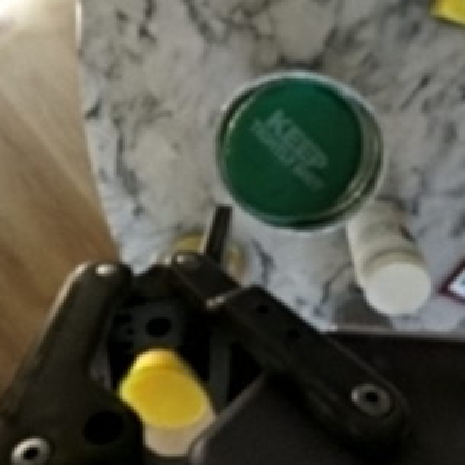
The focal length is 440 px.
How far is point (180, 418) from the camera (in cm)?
29.0
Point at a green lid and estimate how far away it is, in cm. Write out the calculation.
Position in the image: (296, 124)
Endpoints: (293, 79), (293, 221)
Span in pixels = 221 - 79 = 142 px
Physical span ≈ 8.3 cm
Depth = focal length × physical span / span in pixels = 440 × 8.3 / 142 = 25.7 cm
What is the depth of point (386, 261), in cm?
30.4
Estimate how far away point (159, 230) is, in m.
0.41
